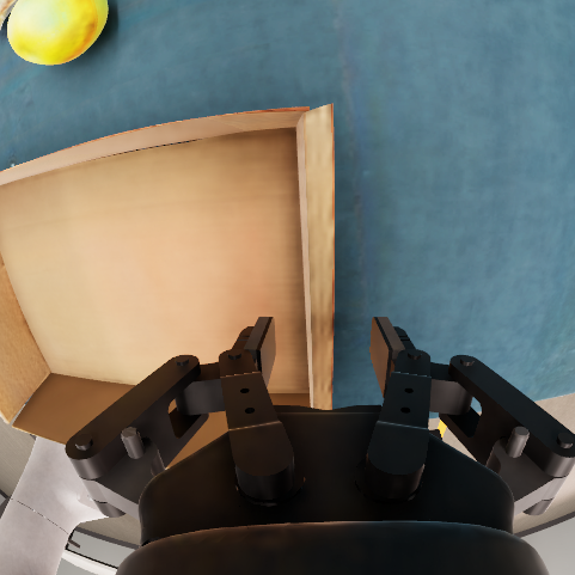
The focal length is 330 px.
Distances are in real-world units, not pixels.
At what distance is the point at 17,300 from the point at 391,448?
421 millimetres

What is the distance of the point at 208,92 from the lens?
20.1cm

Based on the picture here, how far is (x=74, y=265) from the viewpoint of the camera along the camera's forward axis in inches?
10.76

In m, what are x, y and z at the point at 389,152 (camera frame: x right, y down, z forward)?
(0.070, -0.095, 0.211)

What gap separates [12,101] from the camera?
0.654 ft

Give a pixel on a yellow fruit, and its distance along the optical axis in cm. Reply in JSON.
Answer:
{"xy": [78, 23], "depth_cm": 13.4}

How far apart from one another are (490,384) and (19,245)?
0.40 metres

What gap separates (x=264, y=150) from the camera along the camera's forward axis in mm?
216

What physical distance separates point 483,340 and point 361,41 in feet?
0.92

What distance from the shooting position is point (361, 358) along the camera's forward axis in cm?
29.9

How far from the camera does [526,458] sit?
63mm

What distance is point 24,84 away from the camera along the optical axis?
193 mm

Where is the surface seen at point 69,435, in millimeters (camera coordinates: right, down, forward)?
(-235, 153, 275)

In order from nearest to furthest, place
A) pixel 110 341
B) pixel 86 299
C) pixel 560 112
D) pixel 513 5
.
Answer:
pixel 513 5
pixel 560 112
pixel 86 299
pixel 110 341

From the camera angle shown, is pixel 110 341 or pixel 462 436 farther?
pixel 110 341

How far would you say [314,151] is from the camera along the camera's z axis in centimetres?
12.3

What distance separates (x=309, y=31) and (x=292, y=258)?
169 millimetres

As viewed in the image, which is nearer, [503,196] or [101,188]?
[503,196]
